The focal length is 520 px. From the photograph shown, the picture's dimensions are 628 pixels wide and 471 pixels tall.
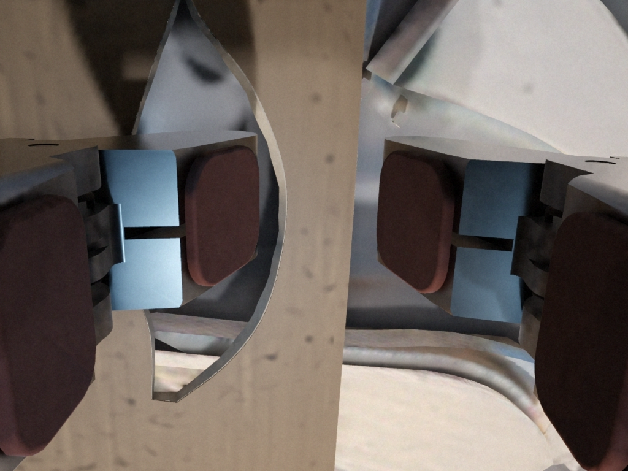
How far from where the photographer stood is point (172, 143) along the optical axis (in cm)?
11.1

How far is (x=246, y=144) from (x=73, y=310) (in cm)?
6.9

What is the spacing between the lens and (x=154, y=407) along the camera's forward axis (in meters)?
0.158

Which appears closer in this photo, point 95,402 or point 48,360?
point 48,360

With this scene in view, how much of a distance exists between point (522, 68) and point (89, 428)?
0.174 meters

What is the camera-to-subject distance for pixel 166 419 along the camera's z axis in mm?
160

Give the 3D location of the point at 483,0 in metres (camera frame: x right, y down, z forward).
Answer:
(0.050, -0.070, 0.155)

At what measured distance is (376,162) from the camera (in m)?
0.184

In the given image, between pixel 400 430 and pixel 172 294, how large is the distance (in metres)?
0.124

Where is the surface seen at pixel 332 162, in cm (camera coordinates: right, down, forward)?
(0.5, -2.1, 14.7)

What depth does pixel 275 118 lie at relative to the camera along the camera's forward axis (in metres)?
0.140

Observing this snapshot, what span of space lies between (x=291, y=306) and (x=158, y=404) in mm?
50

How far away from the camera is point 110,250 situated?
0.101 meters

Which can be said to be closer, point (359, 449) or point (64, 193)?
point (64, 193)

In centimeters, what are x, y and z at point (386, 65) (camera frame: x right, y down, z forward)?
(2.2, -5.3, 16.3)

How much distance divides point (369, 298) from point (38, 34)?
140mm

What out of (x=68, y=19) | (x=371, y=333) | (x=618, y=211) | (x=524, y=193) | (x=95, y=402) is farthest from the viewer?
(x=371, y=333)

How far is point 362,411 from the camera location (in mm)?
188

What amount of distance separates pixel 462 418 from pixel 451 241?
0.121 metres

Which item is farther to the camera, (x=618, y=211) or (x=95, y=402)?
(x=95, y=402)

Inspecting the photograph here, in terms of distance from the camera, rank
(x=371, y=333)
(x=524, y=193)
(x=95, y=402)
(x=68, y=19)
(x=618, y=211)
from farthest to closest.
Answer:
(x=371, y=333)
(x=95, y=402)
(x=68, y=19)
(x=524, y=193)
(x=618, y=211)

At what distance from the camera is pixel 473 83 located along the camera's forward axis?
0.538 ft

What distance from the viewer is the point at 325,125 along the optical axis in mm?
143
